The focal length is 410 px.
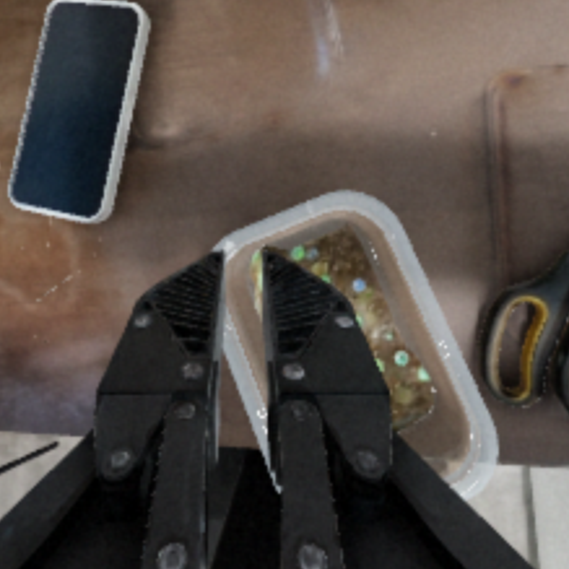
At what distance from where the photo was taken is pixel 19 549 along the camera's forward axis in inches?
2.87

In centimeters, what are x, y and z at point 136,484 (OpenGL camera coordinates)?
(-2.7, -3.0, -8.1)

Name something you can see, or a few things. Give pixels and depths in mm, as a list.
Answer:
- white-edged phone [58, 115]: 252 mm

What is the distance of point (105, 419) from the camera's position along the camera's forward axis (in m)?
0.088

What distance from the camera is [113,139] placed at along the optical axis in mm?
253

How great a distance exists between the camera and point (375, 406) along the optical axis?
9.6 cm

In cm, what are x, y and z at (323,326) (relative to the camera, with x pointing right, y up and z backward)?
(0.9, -0.5, -11.8)

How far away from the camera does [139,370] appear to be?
0.099 m

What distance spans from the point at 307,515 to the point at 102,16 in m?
0.306

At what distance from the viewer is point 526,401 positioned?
0.887ft

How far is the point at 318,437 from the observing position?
0.288 feet

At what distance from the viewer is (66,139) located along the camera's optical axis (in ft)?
0.838

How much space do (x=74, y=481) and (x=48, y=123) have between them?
0.873 feet
